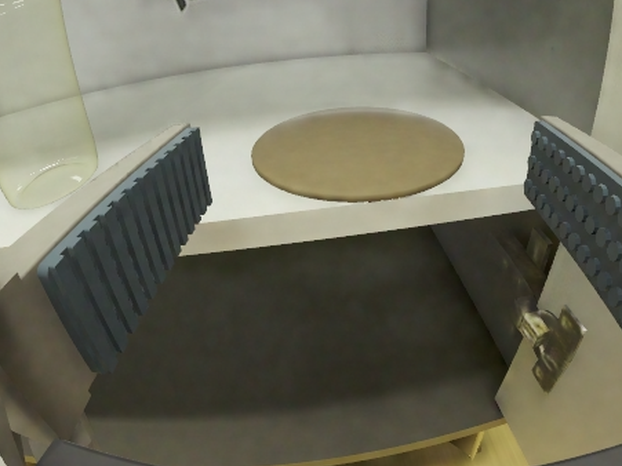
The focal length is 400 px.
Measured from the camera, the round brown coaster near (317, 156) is seventeen centimetres away.
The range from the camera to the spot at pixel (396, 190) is fourteen centimetres.
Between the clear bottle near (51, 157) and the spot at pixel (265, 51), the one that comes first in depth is the clear bottle near (51, 157).
